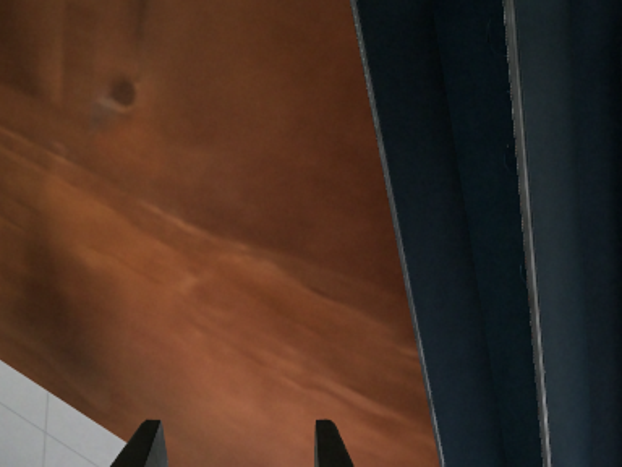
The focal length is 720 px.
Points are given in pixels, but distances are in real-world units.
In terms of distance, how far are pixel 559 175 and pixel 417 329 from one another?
70 millimetres

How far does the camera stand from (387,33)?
0.20 meters

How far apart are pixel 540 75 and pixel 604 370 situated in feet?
0.34

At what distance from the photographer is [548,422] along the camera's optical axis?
0.516 ft

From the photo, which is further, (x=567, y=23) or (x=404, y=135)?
(x=404, y=135)

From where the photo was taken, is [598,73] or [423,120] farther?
[423,120]

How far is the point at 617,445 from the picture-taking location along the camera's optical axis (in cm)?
21.7

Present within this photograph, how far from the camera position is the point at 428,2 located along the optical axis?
22.9 cm

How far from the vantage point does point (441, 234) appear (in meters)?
0.23

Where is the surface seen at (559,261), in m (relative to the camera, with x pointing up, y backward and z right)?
(-0.006, -0.164, 0.056)

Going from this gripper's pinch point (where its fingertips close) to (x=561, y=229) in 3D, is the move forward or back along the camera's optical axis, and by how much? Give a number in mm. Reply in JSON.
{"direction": "forward", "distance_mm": 29}

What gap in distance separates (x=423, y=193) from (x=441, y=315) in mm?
39

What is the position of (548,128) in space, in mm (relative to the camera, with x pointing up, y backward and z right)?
(21, -148, 48)

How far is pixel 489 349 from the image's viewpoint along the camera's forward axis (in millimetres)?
265

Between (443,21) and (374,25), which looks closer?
(374,25)

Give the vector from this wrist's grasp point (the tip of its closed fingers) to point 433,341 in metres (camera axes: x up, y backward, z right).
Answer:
(0.006, -0.086, 0.050)

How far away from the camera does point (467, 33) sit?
0.753ft

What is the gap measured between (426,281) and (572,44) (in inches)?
3.14

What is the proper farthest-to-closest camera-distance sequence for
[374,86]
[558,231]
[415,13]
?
[415,13], [374,86], [558,231]

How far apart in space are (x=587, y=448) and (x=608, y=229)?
6.8 cm

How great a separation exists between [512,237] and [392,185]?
0.218 ft

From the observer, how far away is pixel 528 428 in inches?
10.58

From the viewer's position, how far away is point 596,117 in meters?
0.18

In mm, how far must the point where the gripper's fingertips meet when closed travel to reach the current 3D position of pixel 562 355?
81

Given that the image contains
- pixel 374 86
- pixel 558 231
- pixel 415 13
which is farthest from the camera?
pixel 415 13

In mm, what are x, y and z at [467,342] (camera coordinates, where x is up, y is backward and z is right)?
(-37, -246, 53)
